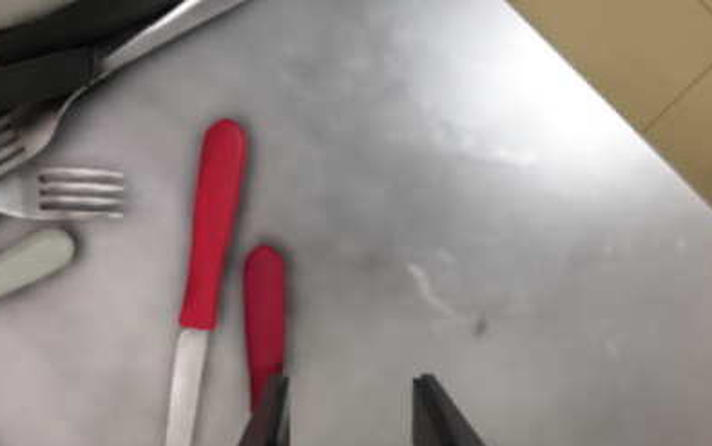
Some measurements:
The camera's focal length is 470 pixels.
Query: How far is the steel fork at 46,111 located from the red handled knife at 263,281? (Unit: inches) Digits only.
Result: 4.9
Query: Check whether the distance from the camera to the red handled knife at 263,281 is below 6.2 inches. Answer yes or no.
Result: No
Query: Could you check which is nearer to the camera, the spot at pixel 609,33 or the steel fork at 46,111?
Result: steel fork at 46,111
Query: Tell me how far into the scene the spot at pixel 165,93 sits, measured from the camera. (Unit: inches) Digits only.
Result: 8.3
Query: Estimate how far from the lens the spot at pixel 524,75 is. (Unit: inches) Digits only.
Result: 8.7
Query: distance camera the spot at pixel 604,203
(Unit: inches) Digits only.
Result: 9.1
